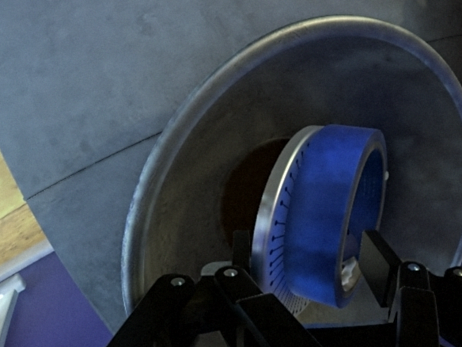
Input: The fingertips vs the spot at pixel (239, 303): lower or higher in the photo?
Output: Higher.
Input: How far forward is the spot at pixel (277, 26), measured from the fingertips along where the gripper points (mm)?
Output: 43 mm.
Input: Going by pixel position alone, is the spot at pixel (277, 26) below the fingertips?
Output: No.
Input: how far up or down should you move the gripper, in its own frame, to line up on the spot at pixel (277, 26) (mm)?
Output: 111 mm up.
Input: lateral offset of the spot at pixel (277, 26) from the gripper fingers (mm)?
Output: 13 mm left.
